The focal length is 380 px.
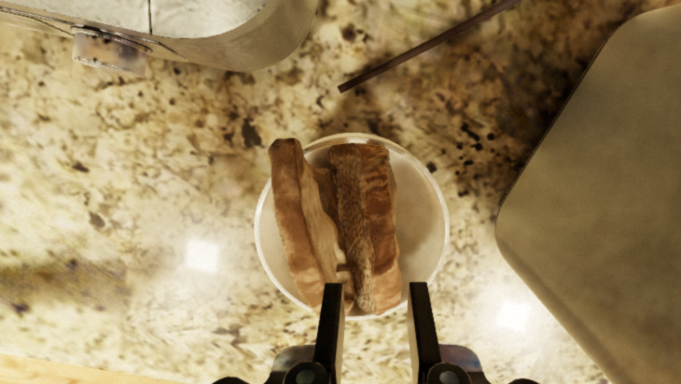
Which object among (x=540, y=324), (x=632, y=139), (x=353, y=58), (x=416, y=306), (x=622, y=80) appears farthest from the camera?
(x=540, y=324)

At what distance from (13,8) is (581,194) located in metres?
0.269

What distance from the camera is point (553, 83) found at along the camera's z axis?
0.779 ft

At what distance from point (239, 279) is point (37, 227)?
139mm

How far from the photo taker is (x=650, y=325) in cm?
11.6

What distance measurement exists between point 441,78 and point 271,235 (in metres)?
0.144

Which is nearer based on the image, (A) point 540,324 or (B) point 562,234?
(B) point 562,234

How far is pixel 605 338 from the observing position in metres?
0.135

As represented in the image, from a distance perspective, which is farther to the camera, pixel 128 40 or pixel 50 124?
pixel 50 124

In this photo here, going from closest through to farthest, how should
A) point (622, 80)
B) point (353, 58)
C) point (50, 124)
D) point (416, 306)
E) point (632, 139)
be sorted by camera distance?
point (416, 306)
point (632, 139)
point (622, 80)
point (353, 58)
point (50, 124)

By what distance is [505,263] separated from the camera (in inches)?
10.74

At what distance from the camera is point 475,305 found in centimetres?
28.3

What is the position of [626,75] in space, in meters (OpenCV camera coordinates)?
(0.145, -0.059, 0.182)

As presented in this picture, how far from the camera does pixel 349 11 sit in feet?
0.763

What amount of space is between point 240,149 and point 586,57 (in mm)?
231

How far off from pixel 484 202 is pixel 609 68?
0.353 ft

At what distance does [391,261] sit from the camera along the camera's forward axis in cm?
16.2

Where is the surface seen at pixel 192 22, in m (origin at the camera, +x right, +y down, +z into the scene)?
(-0.060, -0.070, 0.165)

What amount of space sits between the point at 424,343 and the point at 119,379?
166.6 centimetres

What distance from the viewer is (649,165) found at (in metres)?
0.143

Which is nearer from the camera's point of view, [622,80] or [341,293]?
[341,293]

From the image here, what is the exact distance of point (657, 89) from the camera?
6.21 inches

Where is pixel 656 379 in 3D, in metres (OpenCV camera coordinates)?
(0.098, 0.058, 0.111)
